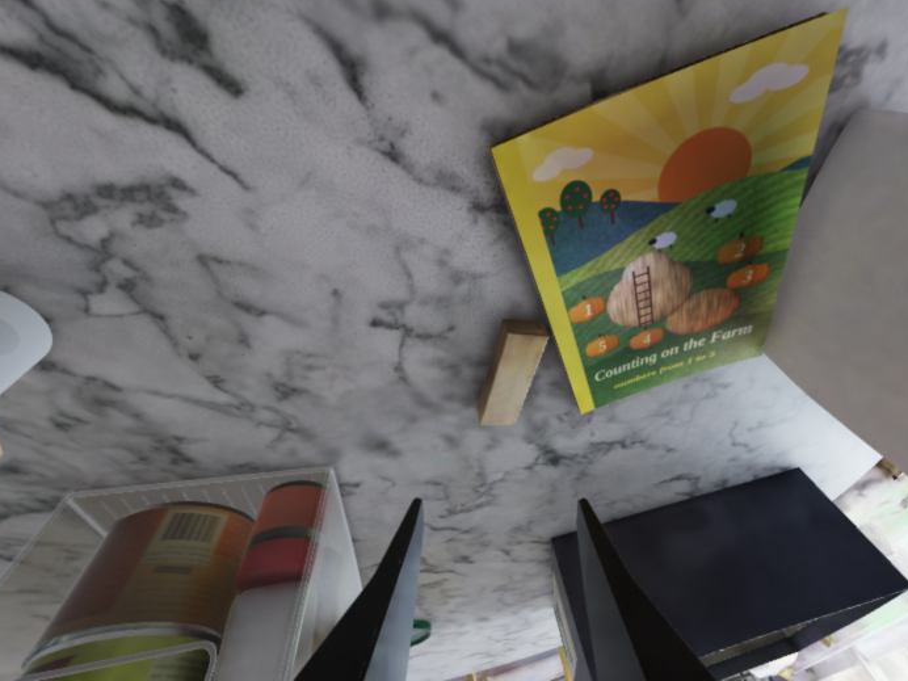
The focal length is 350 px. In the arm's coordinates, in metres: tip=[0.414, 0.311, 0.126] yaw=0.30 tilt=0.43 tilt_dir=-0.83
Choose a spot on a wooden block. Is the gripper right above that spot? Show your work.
Wooden block: at (497, 406)
Going straight down, the gripper lands at: (465, 335)
Offset right in the image ≈ 0.017 m
Offset up in the image ≈ -0.048 m
Image right, in the arm's axes = (cos(yaw), sin(yaw)) = (cos(0.30), sin(0.30)) = (0.955, 0.296)
Image up, in the arm's axes = (-sin(yaw), cos(yaw)) = (-0.296, 0.955)
Move = offset right × image right + offset up × image up = 0.017 × (0.955, 0.296) + (-0.048) × (-0.296, 0.955) = (0.030, -0.041) m
Goal = tip + move = (0.414, 0.311) + (0.030, -0.041) = (0.444, 0.270) m
Distance to move = √(0.030² + (-0.041)²) = 0.051 m
Lined up (within 0.02 m)? 0.051 ≥ 0.02, so no
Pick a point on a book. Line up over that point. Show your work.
Book: at (622, 243)
Going straight down, the gripper lands at: (465, 335)
Offset right in the image ≈ 0.079 m
Offset up in the image ≈ 0.054 m
Image right, in the arm's axes = (cos(yaw), sin(yaw)) = (cos(0.30), sin(0.30)) = (0.955, 0.296)
Image up, in the arm's axes = (-sin(yaw), cos(yaw)) = (-0.296, 0.955)
Move = offset right × image right + offset up × image up = 0.079 × (0.955, 0.296) + 0.054 × (-0.296, 0.955) = (0.059, 0.075) m
Goal = tip + move = (0.414, 0.311) + (0.059, 0.075) = (0.473, 0.386) m
Distance to move = √(0.059² + 0.075²) = 0.095 m
Lined up before the move (within 0.02 m)? 0.095 ≥ 0.02, so no
